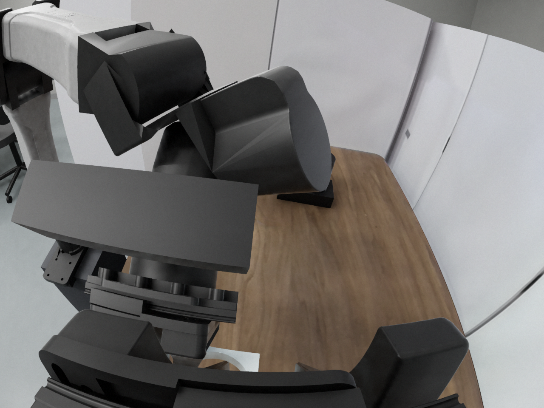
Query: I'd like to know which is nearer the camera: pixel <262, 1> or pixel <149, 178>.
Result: pixel <149, 178>
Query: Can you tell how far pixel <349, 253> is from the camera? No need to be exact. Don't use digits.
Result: forty-seven centimetres
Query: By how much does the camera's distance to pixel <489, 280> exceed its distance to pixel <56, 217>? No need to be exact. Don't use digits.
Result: twenty-six centimetres
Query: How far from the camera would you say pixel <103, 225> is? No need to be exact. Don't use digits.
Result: seven centimetres
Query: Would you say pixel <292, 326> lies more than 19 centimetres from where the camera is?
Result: yes
